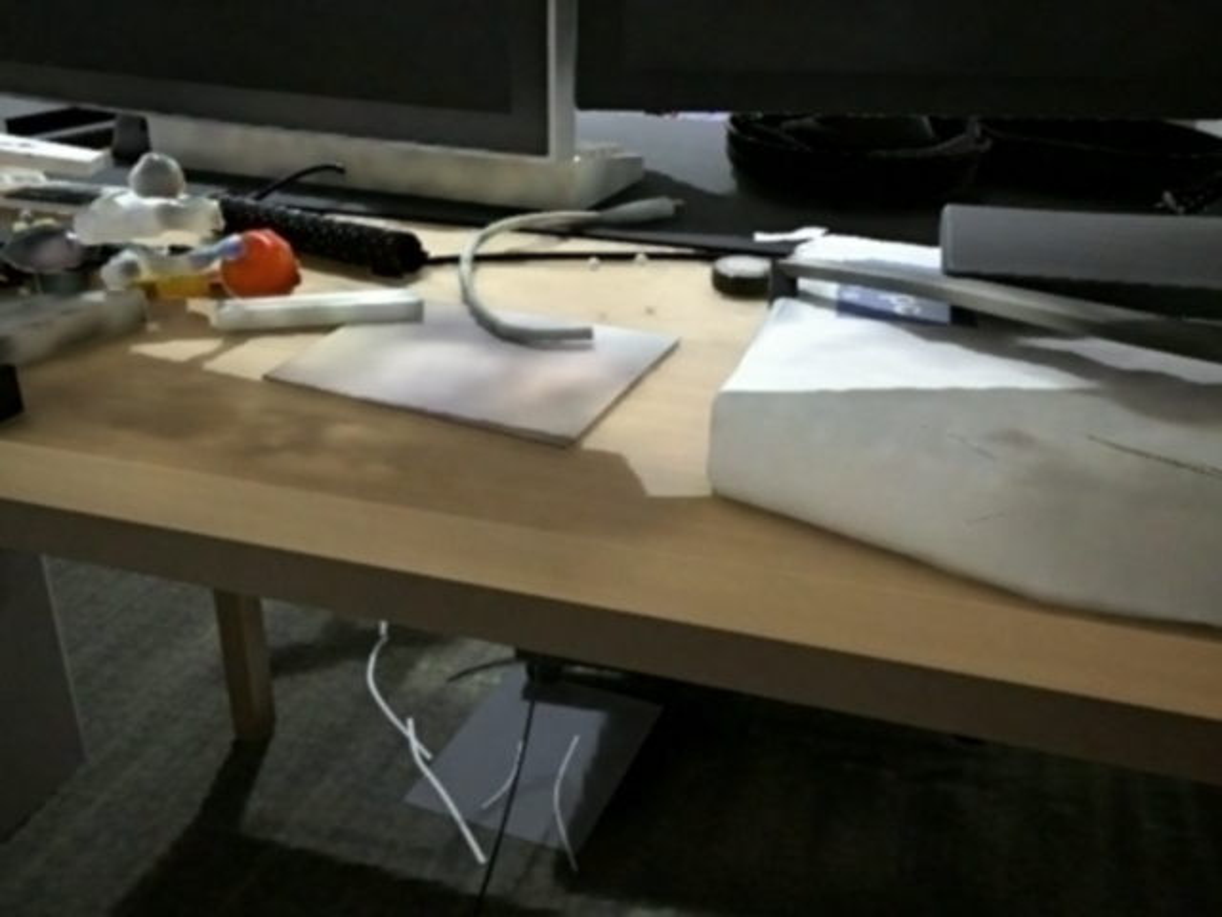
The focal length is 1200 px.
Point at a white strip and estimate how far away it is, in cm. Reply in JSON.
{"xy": [340, 304], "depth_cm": 55.0}
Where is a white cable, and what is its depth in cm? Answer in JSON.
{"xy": [648, 213], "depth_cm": 71.4}
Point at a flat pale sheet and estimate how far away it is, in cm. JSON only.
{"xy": [442, 344], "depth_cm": 52.8}
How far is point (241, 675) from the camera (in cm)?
140.7
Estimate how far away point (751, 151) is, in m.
0.79
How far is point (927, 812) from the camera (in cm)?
135.2
